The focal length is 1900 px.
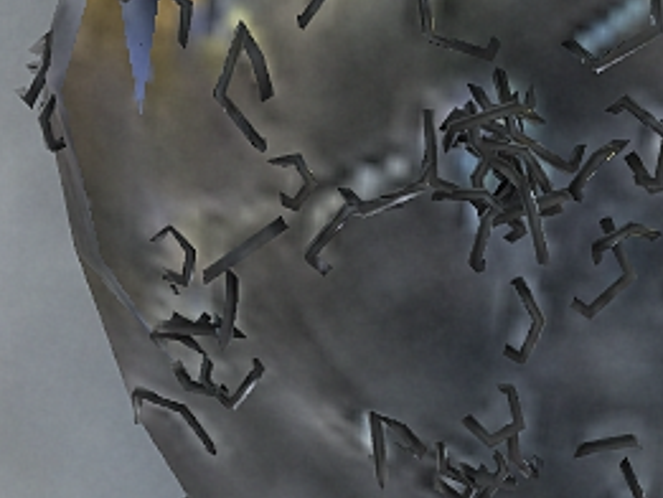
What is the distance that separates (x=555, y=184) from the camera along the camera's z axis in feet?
0.38

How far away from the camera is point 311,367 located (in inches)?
4.79

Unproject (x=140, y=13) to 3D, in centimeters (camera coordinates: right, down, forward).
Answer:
(-1.2, -1.5, 12.2)

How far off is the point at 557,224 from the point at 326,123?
16 millimetres

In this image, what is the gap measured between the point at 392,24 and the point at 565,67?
0.035ft

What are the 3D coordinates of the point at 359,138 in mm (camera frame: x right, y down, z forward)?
(2, -7, 117)

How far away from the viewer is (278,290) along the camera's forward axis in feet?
0.39

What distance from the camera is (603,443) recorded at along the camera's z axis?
119 millimetres

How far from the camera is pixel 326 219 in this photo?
117 mm

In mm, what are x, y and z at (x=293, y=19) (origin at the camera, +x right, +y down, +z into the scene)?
(-2, -14, 117)

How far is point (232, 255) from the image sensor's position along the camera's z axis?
0.381 feet

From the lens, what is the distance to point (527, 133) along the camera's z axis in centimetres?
11.7

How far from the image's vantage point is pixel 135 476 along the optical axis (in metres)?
0.17

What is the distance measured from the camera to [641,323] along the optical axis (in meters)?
0.12
